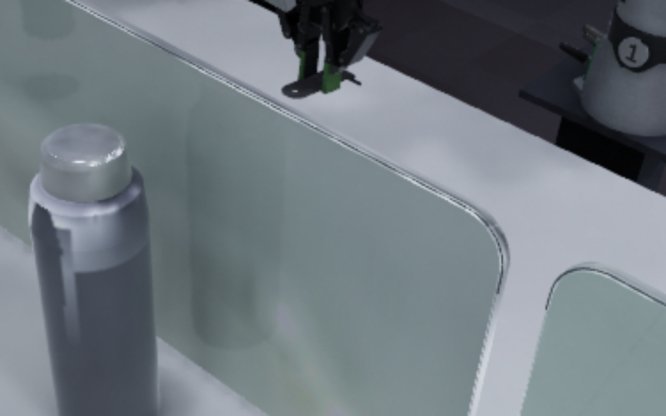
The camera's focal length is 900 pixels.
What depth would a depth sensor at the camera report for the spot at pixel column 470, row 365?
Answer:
That's 572 millimeters.
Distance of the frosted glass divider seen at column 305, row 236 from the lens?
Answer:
Around 626 millimeters.
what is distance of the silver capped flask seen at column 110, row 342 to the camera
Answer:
I'd say 685 millimeters.
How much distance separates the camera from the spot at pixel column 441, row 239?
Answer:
Close to 539 millimeters.
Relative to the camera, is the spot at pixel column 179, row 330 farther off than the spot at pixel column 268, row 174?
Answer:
Yes.
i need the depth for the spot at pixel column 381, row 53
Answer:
I'd estimate 2879 millimeters.
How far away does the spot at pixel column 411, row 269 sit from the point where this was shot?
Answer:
Roughly 569 millimeters.
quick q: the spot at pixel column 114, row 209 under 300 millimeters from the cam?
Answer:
No.
